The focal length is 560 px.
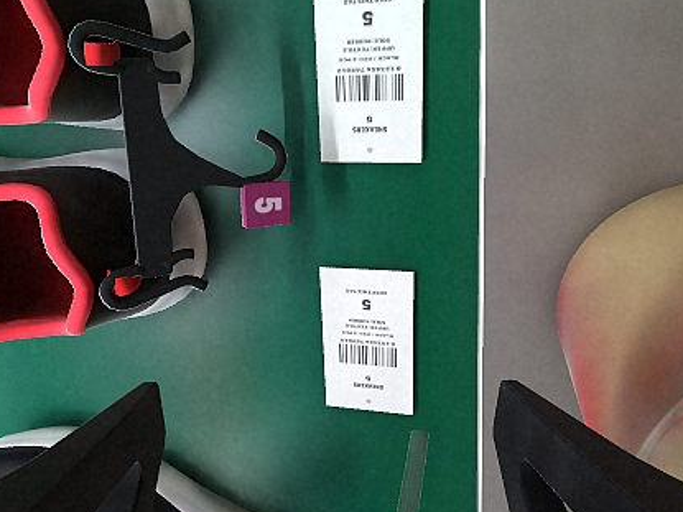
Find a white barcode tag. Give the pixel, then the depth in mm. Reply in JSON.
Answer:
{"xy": [374, 374], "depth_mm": 294}

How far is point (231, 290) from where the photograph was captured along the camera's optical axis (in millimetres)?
299

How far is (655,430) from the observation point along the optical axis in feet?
0.434

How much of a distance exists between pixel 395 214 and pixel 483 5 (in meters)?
0.097

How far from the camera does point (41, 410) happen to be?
361 mm

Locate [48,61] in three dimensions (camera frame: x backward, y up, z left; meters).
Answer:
(-0.188, 0.067, 0.101)

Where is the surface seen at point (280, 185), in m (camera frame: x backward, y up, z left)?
(-0.237, 0.030, 0.026)

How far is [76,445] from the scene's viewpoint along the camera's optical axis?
0.264 feet

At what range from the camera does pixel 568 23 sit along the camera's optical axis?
0.672 feet

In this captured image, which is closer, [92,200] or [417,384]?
[92,200]

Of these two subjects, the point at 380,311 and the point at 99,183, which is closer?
the point at 99,183

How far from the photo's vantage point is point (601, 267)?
0.203 metres

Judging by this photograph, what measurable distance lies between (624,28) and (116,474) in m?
0.212

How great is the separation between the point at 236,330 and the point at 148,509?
20.5cm

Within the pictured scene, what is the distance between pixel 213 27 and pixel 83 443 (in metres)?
0.216

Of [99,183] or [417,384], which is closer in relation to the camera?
[99,183]

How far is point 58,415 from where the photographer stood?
1.178 ft

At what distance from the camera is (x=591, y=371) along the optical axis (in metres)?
0.179
